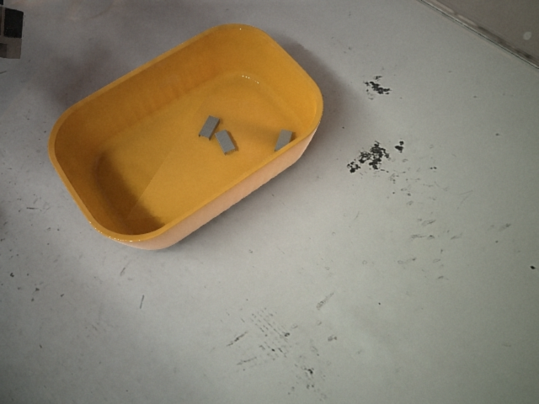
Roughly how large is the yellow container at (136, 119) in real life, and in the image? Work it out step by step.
Real size ≈ 24.8 cm
Edge pixels: (77, 205), (294, 60)
Size in the image = √((294 − 77)² + (205 − 60)²) = 261 px
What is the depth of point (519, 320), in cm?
41.0
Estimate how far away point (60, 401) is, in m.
0.39
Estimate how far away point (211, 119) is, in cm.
49.3
